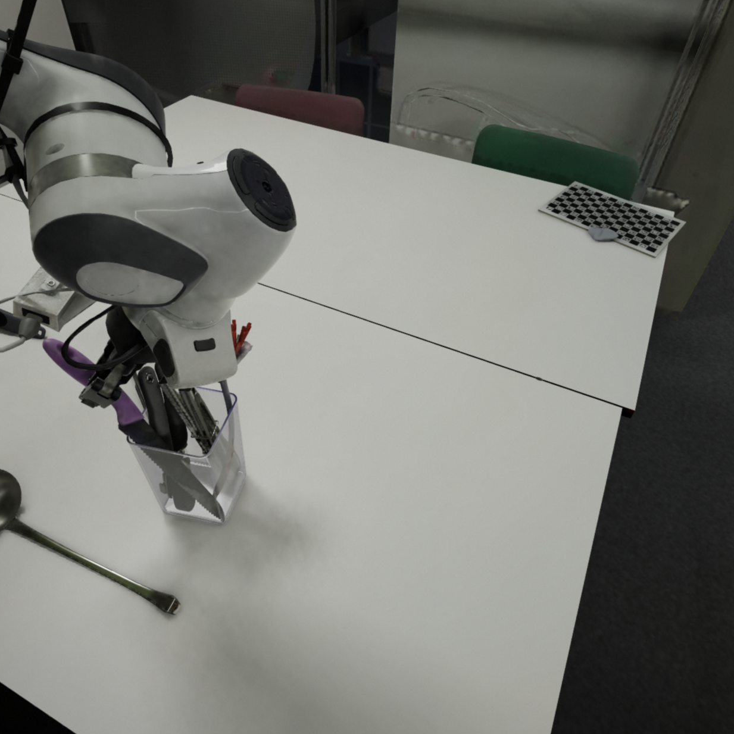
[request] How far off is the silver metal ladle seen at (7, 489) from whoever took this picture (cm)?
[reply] 77.8 centimeters
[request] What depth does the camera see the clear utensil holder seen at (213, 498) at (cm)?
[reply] 72.3 centimeters
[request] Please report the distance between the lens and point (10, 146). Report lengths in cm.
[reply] 42.2 centimeters
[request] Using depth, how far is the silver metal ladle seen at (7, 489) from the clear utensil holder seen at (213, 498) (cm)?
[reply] 30.0 centimeters
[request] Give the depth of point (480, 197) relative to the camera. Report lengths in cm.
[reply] 146.0 centimeters
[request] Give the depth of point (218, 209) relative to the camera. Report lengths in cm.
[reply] 39.5 centimeters
